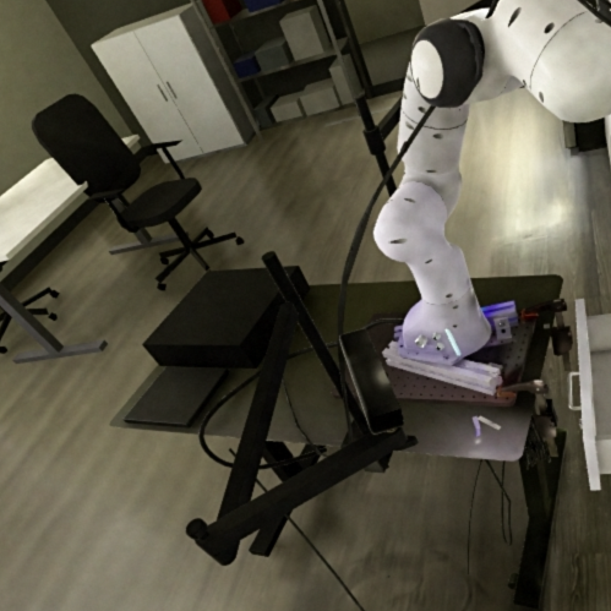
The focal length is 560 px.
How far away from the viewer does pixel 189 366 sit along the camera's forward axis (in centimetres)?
173.9

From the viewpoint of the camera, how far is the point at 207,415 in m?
1.482

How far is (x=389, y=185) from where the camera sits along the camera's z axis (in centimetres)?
142.2

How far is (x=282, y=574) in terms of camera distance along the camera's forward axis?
1913 mm

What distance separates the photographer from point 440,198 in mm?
1047

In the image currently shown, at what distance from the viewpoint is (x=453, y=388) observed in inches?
47.50

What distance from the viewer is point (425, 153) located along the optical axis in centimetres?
94.9
